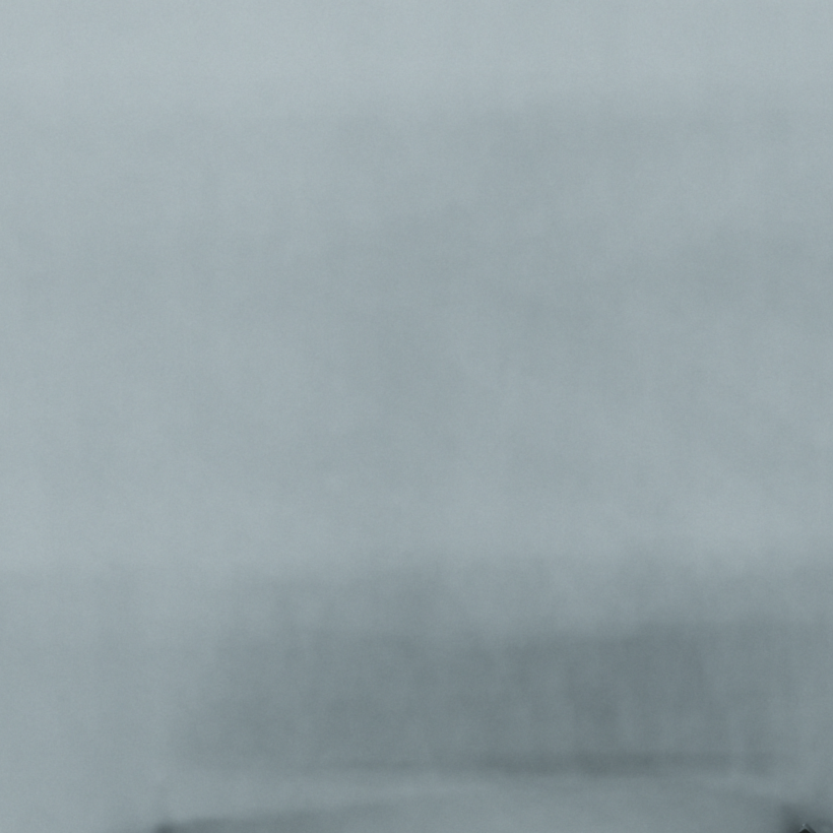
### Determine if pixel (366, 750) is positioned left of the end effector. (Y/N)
Y

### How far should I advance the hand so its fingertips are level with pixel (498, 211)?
It's 2.8 centimeters.

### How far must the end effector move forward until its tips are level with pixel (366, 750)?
About 0.8 centimeters.

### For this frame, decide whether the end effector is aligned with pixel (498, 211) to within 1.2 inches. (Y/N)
N

